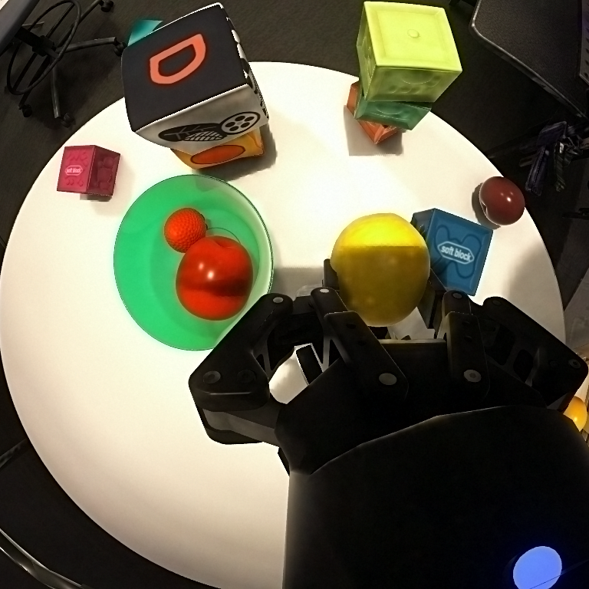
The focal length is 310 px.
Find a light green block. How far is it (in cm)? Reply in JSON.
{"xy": [421, 54], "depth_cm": 13.5}
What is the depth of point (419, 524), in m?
0.031
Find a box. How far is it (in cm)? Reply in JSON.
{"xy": [208, 92], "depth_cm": 14.3}
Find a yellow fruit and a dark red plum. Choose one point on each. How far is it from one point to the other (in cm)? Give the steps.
Yellow fruit: at (385, 296), depth ≈ 13.7 cm
Dark red plum: at (501, 193), depth ≈ 25.3 cm
Offset across the image ≈ 17.9 cm
Depth offset = 25.3 - 13.7 = 11.6 cm
Total distance = sqrt(offset across the image^2 + depth offset^2) = sqrt(17.9^2 + 11.6^2) = 21.3 cm
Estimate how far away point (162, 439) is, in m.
0.370
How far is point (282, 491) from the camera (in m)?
0.384
